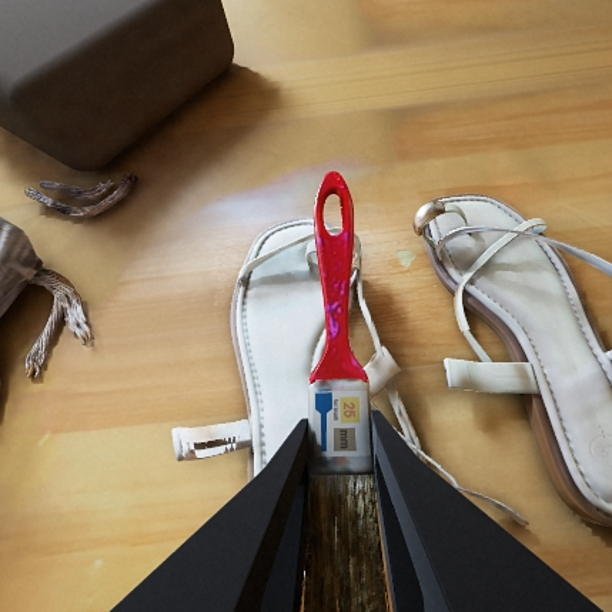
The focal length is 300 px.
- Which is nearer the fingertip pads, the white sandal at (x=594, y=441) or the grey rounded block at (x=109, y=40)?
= white sandal
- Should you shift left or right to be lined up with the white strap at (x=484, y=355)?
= right
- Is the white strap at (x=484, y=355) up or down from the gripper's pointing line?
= down
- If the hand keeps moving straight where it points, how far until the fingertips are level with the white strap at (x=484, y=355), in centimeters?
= 9.9
